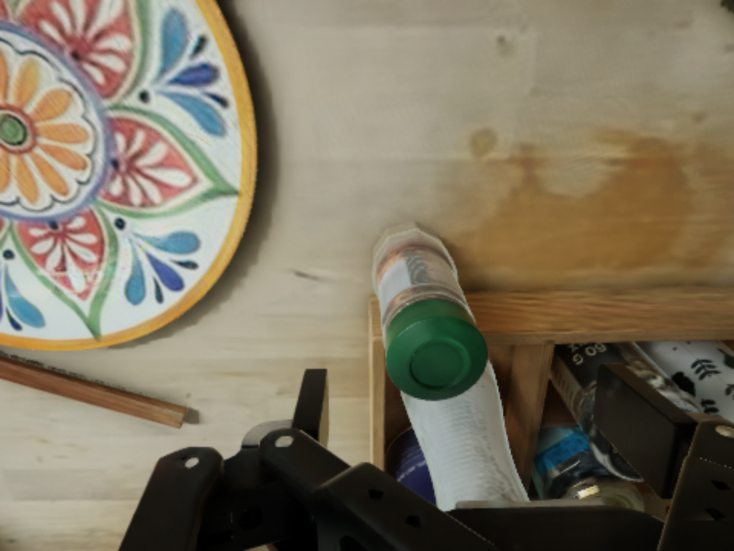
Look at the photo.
Find the depth of the wooden utensil at pixel 175,415. In inches, please.
12.9 in
Give me the difference in range between the spot at 5,366 and the container at pixel 422,267, the first being farther. In inches, please.
3.1 in
Find the depth of the spot at 716,57. In inches, please.
10.0 in
Can you tell how far the spot at 152,446 is from the camera? In inches, please.
14.0 in
Find which of the spot at 8,23 and the spot at 433,542 lies farther from the camera.
the spot at 8,23
i need the depth for the spot at 594,144
In inches, please.
10.7 in
I want to know how far the spot at 210,251 is from the camera. In inches, please.
10.7 in
Using depth, how far is the container at pixel 422,267 from the wooden utensil at pixel 175,415? In inches, please.
8.4 in
